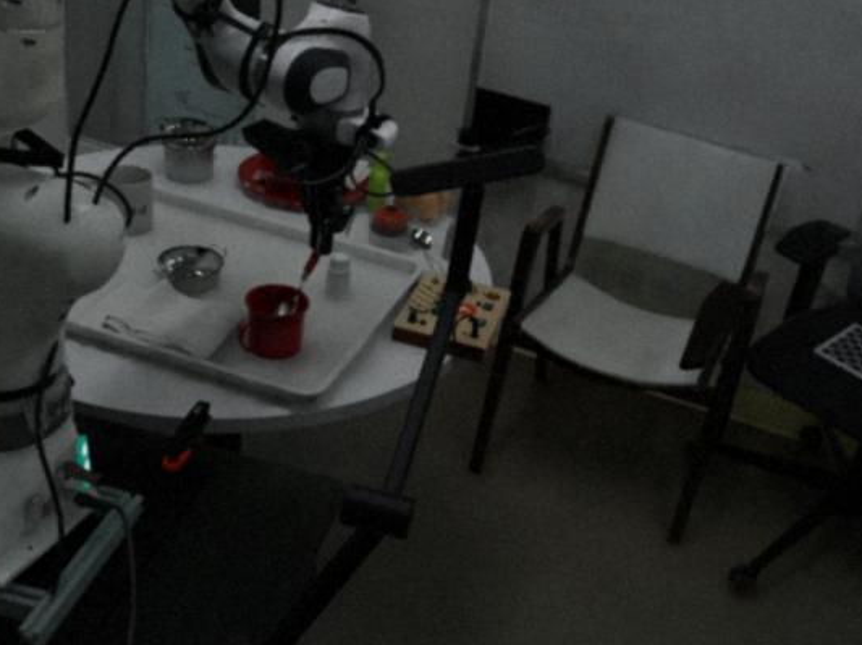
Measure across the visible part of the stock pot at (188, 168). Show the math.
Real size ≈ 8.9 cm
Opposite edges: (163, 161), (213, 165)
Apparent size = sqrt((213 - 163)^2 + (165 - 161)^2) = 50 px
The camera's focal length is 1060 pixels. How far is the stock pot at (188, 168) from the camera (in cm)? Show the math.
Depth = focal length * real size / apparent size = 1060 * 8.9 / 50 = 188.7 cm
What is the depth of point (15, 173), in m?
0.975
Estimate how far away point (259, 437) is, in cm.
252.3
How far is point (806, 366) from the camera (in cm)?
225.0
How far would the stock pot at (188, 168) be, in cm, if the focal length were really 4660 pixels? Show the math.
Depth = focal length * real size / apparent size = 4660 * 8.9 / 50 = 829.5 cm
